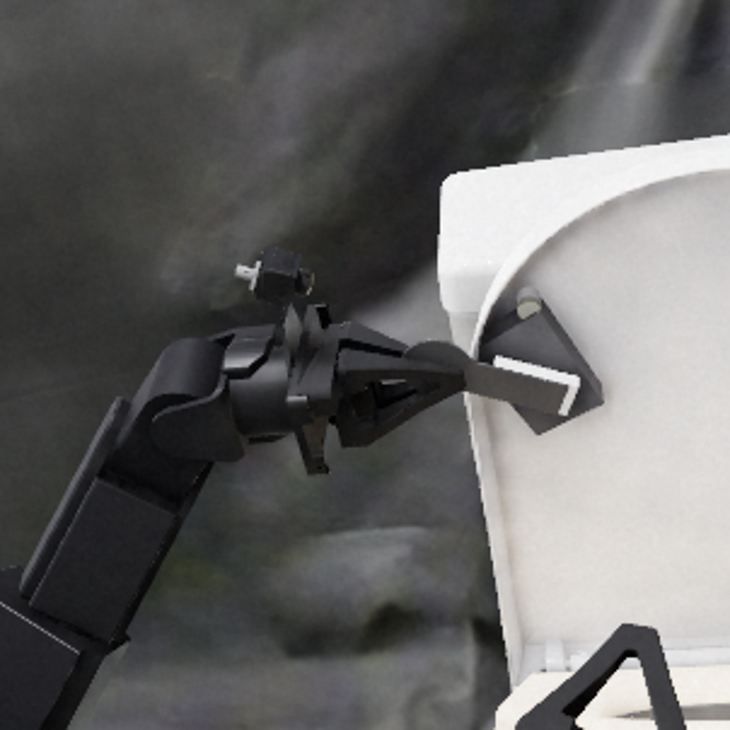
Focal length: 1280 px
So which is further, the point at x=472, y=206 or the point at x=112, y=690? point at x=112, y=690
So which is further, the point at x=329, y=624 or the point at x=37, y=56? point at x=329, y=624
So which is further, the point at x=458, y=216 or the point at x=342, y=167? point at x=342, y=167
Say how far the point at x=37, y=56 is from the point at x=329, y=624. In inches, please. Digits only. 28.2
